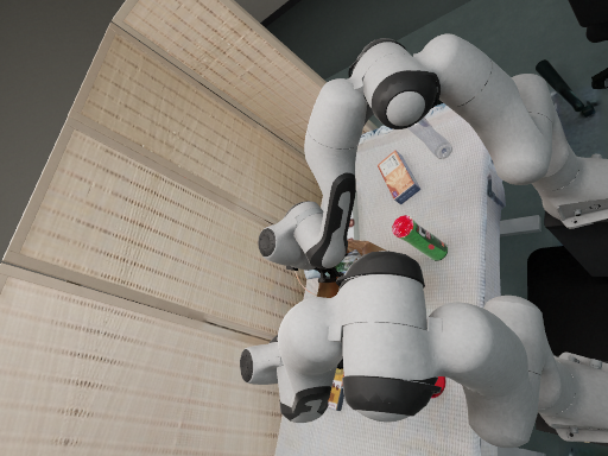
range to the clear plastic bottle at [444, 149] (cm) = 144.4
range to the biscuit box at [394, 181] (cm) = 154.3
range to point [322, 127] (cm) = 81.7
range to the green chips can at [409, 226] (cm) = 120.6
range to point [549, 192] (cm) = 102.5
